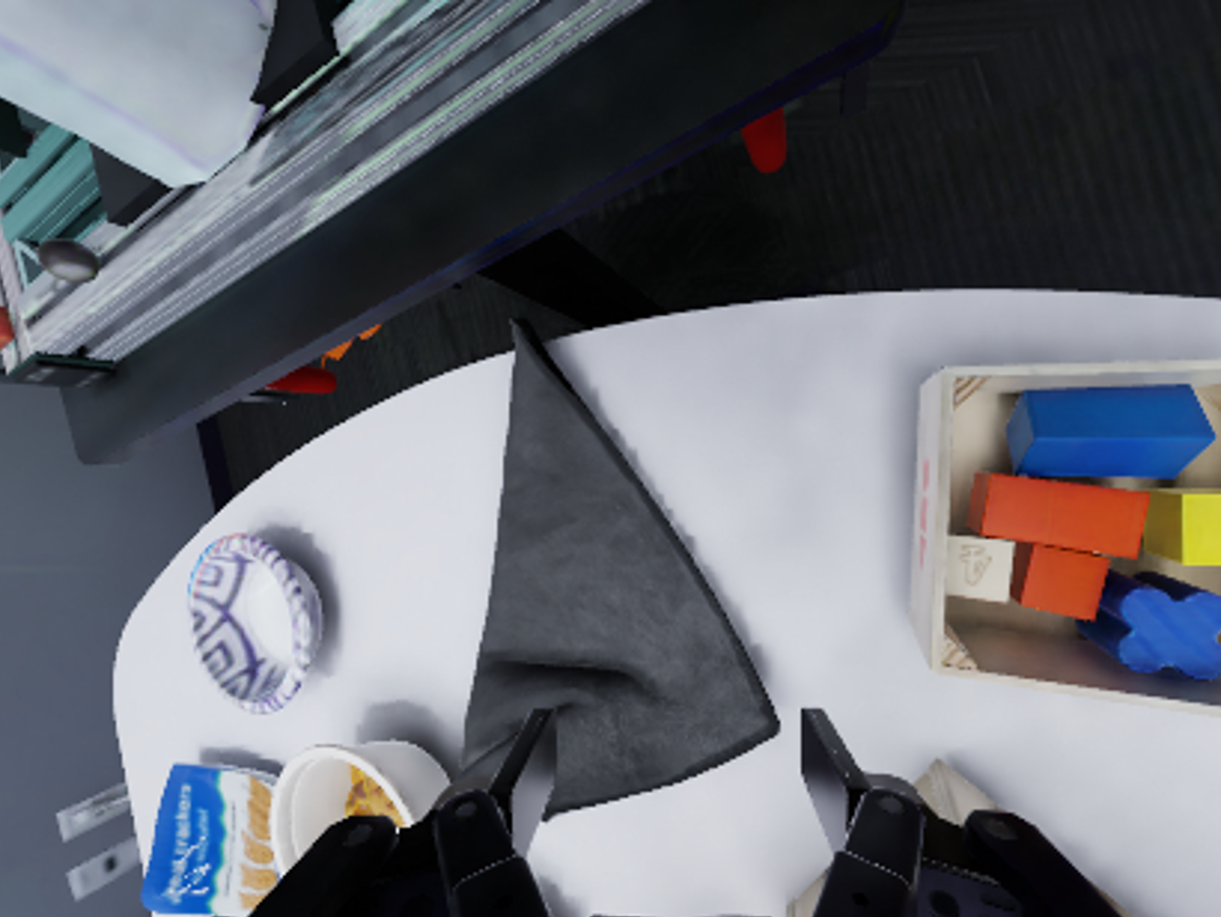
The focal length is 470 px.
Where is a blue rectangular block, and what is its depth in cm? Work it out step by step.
Position in the image: (1133, 418)
Opposite edges: (1109, 387), (1109, 475)
Span in the image = 475 − 387 = 88 px
Physical span ≈ 3.8 cm
Distance from the camera = focal length × physical span / span in the image = 470 × 3.8 / 88 = 20.3 cm
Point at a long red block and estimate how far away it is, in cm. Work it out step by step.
Position in the image: (1040, 507)
Opposite edges: (1052, 544), (1061, 482)
Span in the image = √((1061 − 1052)² + (544 − 482)²) = 63 px
Physical span ≈ 2.8 cm
Distance from the camera = focal length × physical span / span in the image = 470 × 2.8 / 63 = 20.9 cm
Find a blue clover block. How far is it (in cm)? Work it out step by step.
Position in the image: (1177, 626)
Opposite edges: (1148, 672), (1161, 574)
Span in the image = √((1161 − 1148)² + (672 − 574)²) = 99 px
Physical span ≈ 4.4 cm
Distance from the camera = focal length × physical span / span in the image = 470 × 4.4 / 99 = 20.9 cm
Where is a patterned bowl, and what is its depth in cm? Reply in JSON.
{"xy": [257, 626], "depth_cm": 44.0}
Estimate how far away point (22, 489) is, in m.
1.194
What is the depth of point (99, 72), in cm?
18.3
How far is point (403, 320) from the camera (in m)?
1.319
